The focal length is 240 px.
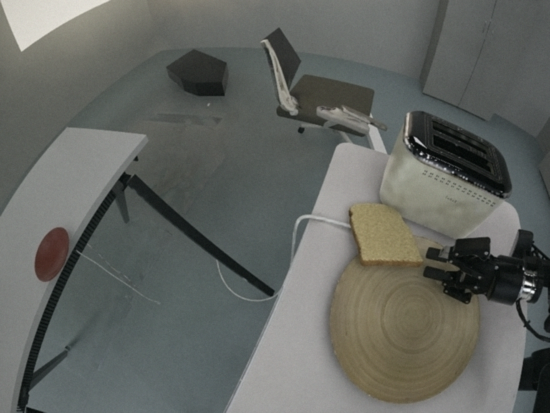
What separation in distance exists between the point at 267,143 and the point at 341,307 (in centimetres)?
146.4

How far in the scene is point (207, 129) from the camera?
1.80m

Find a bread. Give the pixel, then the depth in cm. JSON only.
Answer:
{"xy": [377, 229], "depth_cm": 40.0}

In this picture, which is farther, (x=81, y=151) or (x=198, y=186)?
(x=198, y=186)

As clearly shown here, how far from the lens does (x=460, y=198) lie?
0.33m

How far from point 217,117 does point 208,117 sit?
3.20 inches

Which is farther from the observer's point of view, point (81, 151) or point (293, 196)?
point (293, 196)

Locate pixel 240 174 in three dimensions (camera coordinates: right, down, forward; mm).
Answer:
(-222, -204, 1510)

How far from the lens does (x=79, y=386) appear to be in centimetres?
74.9

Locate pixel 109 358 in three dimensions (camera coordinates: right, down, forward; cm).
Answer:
(-88.0, 81.1, 87.5)

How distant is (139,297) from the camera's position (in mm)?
1079

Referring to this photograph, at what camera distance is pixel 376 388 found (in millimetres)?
265

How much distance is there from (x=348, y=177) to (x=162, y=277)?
1089mm

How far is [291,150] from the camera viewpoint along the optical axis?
160.8 centimetres

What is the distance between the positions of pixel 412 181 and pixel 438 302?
228 millimetres

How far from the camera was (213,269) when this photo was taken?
3.832ft

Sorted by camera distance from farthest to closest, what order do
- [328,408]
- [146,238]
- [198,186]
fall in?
[198,186]
[146,238]
[328,408]

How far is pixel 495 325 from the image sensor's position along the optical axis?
0.29 m

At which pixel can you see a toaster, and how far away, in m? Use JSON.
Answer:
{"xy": [454, 194], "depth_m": 0.330}
